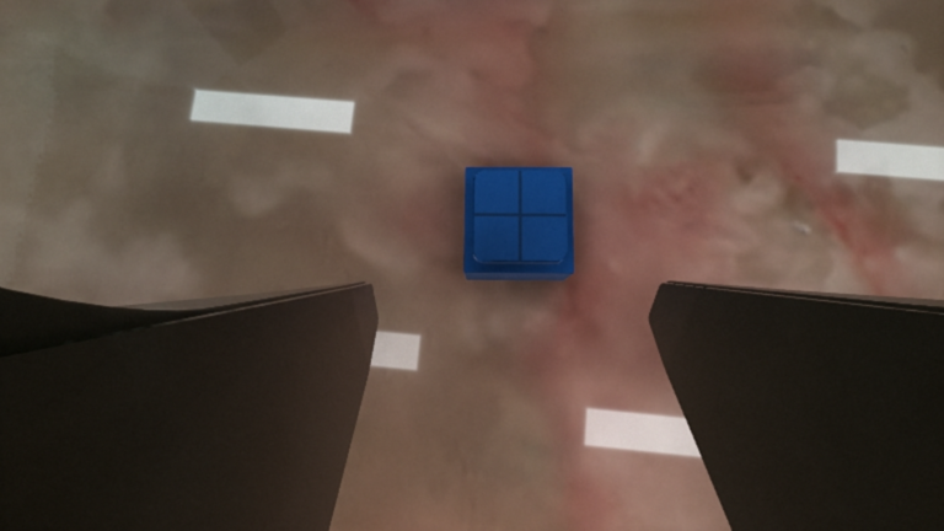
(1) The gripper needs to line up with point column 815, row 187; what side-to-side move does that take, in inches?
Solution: 4.1 inches right
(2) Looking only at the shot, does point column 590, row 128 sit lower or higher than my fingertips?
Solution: higher
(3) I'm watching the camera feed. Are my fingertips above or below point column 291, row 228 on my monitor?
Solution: below
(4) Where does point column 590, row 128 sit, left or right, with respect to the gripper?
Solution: right
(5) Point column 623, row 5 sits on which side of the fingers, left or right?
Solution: right
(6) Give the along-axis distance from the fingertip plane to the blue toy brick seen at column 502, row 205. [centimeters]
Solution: 4.1 centimeters
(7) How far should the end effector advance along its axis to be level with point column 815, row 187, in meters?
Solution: 0.063 meters
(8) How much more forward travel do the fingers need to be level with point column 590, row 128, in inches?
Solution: 3.2 inches
